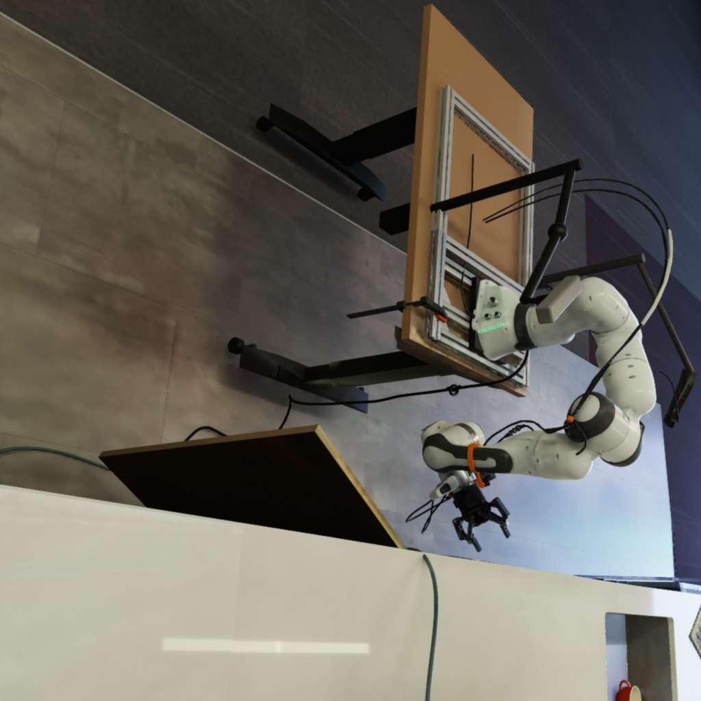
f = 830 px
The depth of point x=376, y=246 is 3.28 m.
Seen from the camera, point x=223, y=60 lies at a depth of 2.77 m.
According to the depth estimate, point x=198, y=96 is 2.65 m from the camera.
